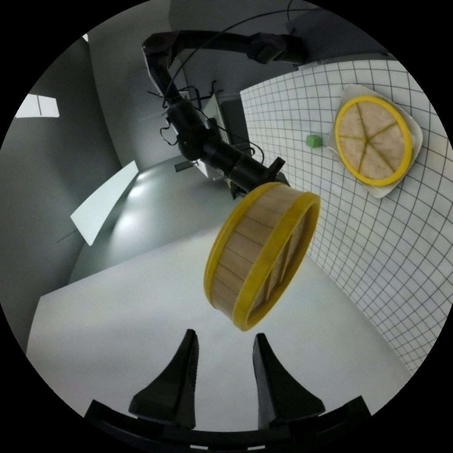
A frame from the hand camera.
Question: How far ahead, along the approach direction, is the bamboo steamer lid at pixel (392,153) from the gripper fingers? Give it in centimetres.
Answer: 14.3 centimetres

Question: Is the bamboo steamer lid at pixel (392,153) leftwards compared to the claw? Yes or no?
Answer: No

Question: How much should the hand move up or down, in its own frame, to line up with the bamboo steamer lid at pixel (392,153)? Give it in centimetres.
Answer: 21.3 centimetres up

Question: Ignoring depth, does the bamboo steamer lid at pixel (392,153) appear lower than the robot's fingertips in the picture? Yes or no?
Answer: No

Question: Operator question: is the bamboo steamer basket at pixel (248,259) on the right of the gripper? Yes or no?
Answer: Yes

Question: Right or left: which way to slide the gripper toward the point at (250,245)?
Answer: Right

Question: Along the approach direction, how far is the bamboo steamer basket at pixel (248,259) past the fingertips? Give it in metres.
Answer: 0.055 metres

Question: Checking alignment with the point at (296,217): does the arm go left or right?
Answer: Right

